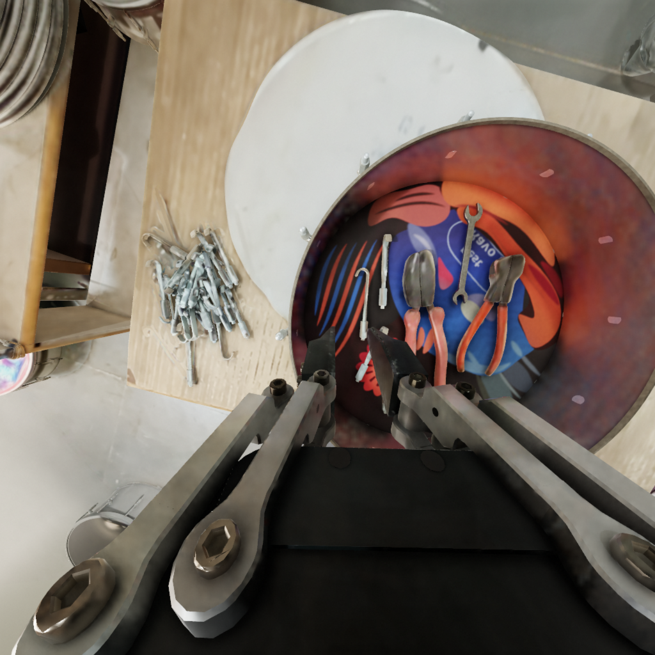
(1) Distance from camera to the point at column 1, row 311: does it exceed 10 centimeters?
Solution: Yes
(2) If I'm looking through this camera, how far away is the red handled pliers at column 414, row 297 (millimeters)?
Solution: 237 millimeters, roughly.
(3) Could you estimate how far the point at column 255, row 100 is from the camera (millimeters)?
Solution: About 225 millimeters.
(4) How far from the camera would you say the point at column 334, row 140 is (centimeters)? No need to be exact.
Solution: It's roughly 23 centimeters from the lens.
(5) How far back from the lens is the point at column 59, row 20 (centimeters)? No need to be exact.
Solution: Its depth is about 26 centimeters.
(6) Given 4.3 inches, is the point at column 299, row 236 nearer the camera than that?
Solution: No
